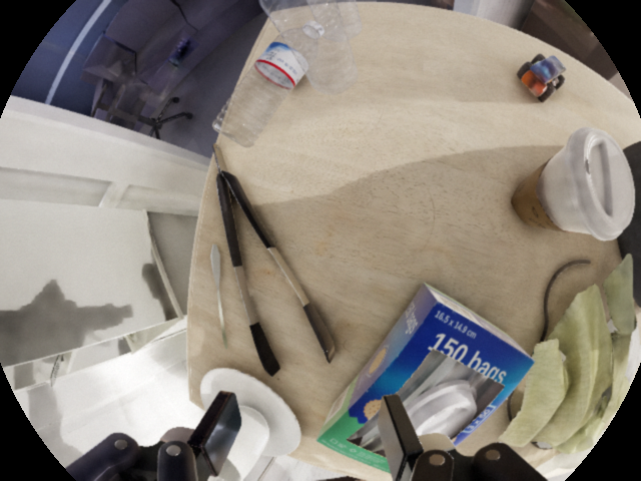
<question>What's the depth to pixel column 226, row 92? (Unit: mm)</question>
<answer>1433</answer>
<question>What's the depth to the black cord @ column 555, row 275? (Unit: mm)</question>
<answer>177</answer>
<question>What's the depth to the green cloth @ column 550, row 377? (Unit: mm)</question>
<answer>138</answer>
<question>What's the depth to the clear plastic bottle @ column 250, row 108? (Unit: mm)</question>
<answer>235</answer>
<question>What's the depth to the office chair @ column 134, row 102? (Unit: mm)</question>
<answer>1084</answer>
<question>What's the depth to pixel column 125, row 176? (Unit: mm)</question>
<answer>393</answer>
